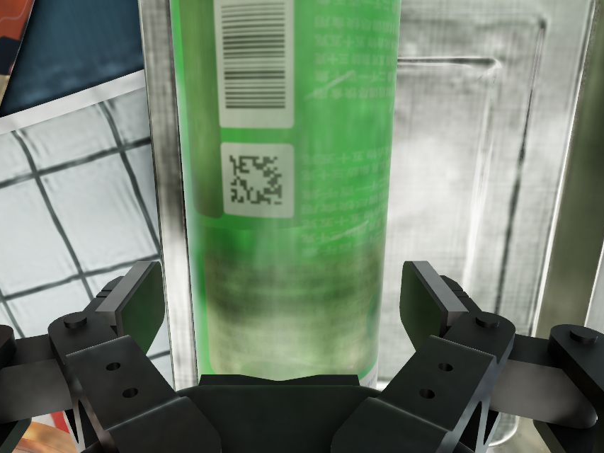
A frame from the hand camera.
Q1. camera to the spot at pixel [171, 97] longer than camera to the spot at pixel [192, 201]? Return JSON.
A1. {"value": true}

Q2. Farther one, the spot at pixel [56, 67] or the spot at pixel [461, 347]? Return JSON.
A2. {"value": "spot at pixel [56, 67]"}

Q3. please estimate depth for the spot at pixel [410, 142]
Use cm. Return JSON.
A3. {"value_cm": 17.9}

Q4. Looking at this photo, what's the depth of the spot at pixel [149, 251], in cm? Return JSON.
A4. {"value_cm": 19.0}

Q5. The spot at pixel [500, 199] — depth, in cm? Return JSON.
A5. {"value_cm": 18.6}

Q6. Measure how far the spot at pixel [149, 251] and the spot at pixel [410, 142] are from each other. Use cm. Return JSON.
A6. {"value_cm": 11.7}

Q7. How far would I have to move to get from the spot at pixel [500, 199] to the spot at pixel [56, 67] in a straight line, in cm? Return JSON.
A7. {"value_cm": 18.5}

